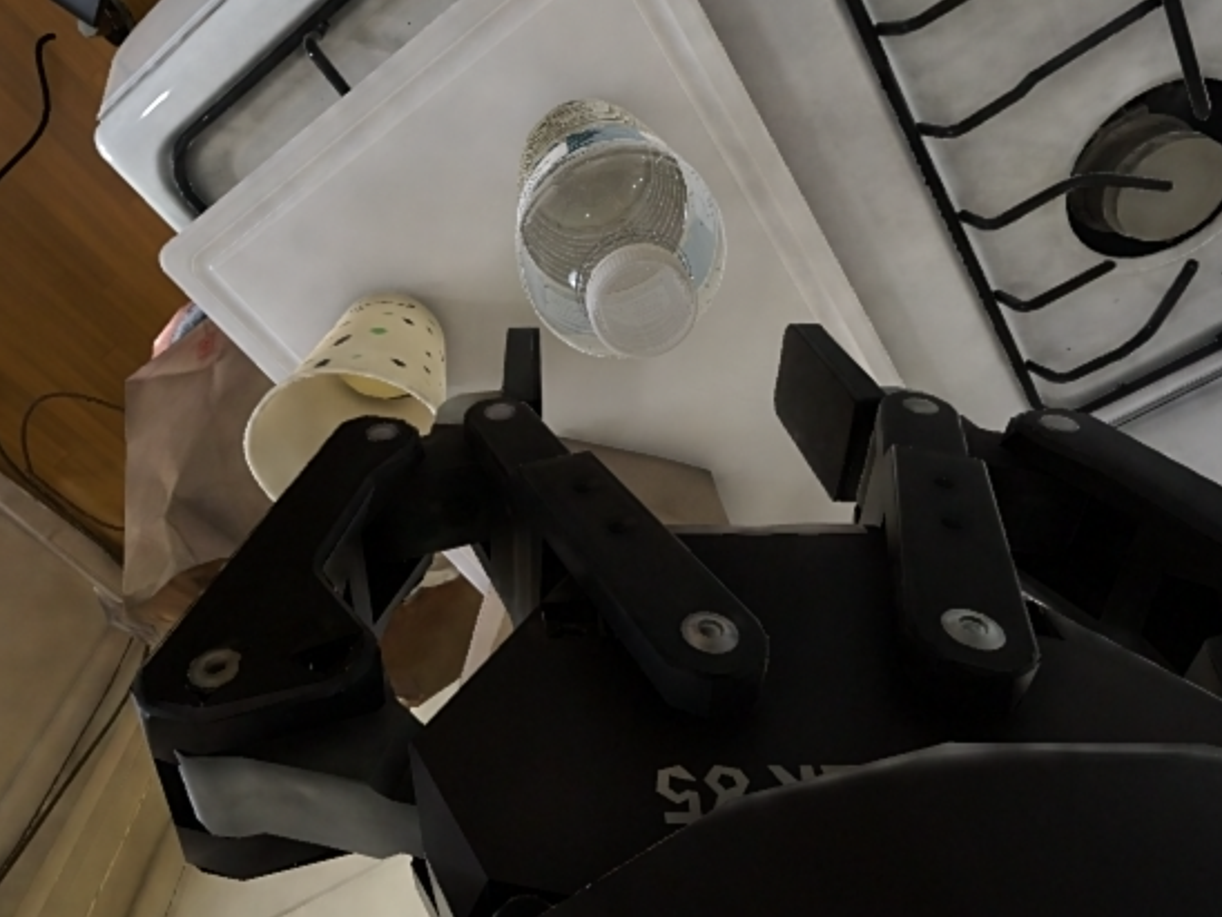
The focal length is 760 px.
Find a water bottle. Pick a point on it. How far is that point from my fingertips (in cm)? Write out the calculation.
Where the fingertips would meet: at (655, 359), depth: about 17.2 cm
Water bottle: at (583, 199), depth: about 21.1 cm
Forward = object depth - fingertip depth = 21.1 - 17.2 = 3.9 cm
Right of the fingertips: about -1.3 cm
Down from the fingertips: about -4.6 cm
Straight-line distance = sqrt(forward^2 + right^2 + down^2) = sqrt(3.9^2 + (-1.3)^2 + (-4.6)^2) = 6.2 cm
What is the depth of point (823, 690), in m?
0.077
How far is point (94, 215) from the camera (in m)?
1.363
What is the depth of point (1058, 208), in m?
0.444
